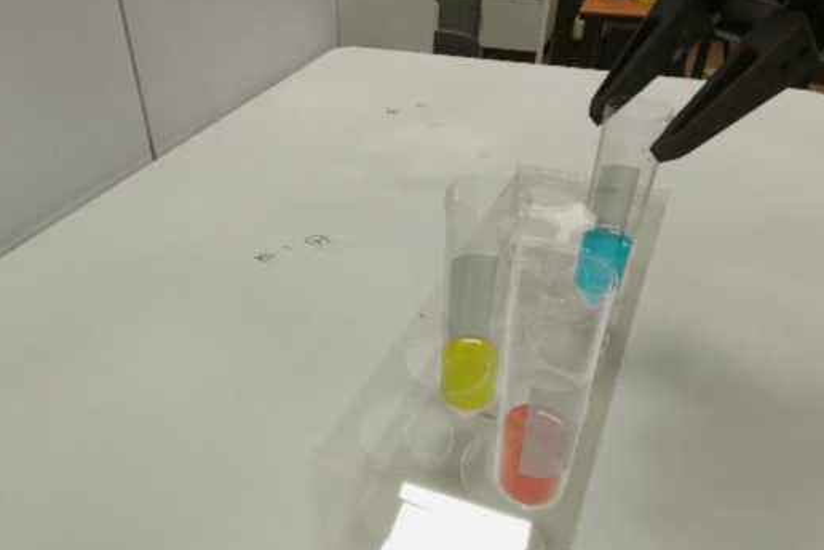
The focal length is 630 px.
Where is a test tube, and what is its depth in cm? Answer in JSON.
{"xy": [615, 176], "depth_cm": 30.2}
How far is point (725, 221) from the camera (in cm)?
45.2
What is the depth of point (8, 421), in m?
0.307
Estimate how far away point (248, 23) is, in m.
0.648
